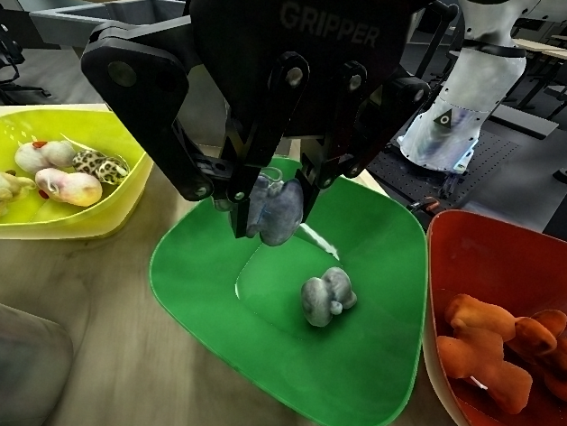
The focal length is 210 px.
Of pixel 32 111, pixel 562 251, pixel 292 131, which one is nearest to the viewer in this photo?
pixel 292 131

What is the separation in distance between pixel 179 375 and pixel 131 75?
0.706 ft

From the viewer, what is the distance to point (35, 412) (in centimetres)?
14.3

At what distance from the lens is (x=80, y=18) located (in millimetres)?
246

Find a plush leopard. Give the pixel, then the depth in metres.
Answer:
[96,164], 0.270 metres

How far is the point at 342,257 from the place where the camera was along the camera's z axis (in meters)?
0.252

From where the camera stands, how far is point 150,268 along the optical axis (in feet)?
0.480

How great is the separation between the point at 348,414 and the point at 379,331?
0.064 meters

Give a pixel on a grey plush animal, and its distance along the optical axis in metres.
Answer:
(334, 300), 0.195 metres

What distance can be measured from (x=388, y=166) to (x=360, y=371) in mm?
553

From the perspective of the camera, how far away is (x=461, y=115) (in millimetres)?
444

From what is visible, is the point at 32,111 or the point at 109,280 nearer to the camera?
the point at 109,280

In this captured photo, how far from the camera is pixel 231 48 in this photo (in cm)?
6.1

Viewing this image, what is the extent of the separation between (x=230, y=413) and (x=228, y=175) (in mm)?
186

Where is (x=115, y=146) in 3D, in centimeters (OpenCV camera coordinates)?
(-24.6, -9.7, 30.2)

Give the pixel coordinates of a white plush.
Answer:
[59, 152]

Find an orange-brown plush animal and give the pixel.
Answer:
(460,357)

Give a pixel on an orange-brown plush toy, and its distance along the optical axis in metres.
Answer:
(548, 353), 0.174 metres

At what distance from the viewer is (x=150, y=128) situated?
65mm

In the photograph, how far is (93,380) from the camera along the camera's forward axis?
0.167 m

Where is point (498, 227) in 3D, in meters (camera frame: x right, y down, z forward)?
(0.220, 0.015, 0.214)

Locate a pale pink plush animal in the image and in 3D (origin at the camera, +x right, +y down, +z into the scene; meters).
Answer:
[86,195], at (-0.244, -0.022, 0.255)

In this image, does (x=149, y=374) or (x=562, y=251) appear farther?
(x=562, y=251)
